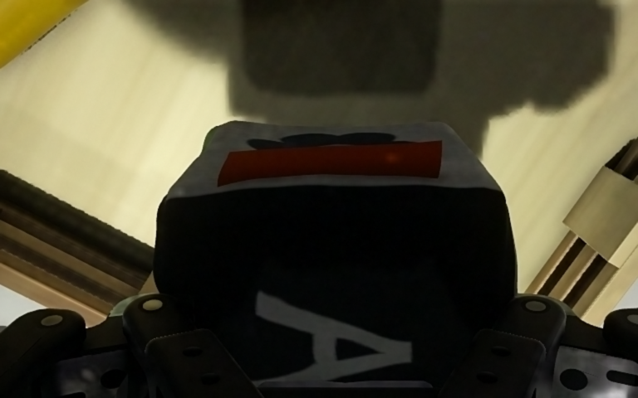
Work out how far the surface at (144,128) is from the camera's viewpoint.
About 11 in.

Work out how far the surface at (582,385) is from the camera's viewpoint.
About 5 in.

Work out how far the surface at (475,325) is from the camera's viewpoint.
About 5 in.

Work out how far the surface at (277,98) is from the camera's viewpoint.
About 11 in.

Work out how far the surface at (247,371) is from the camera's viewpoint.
About 6 in.

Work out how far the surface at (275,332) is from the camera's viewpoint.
About 5 in.

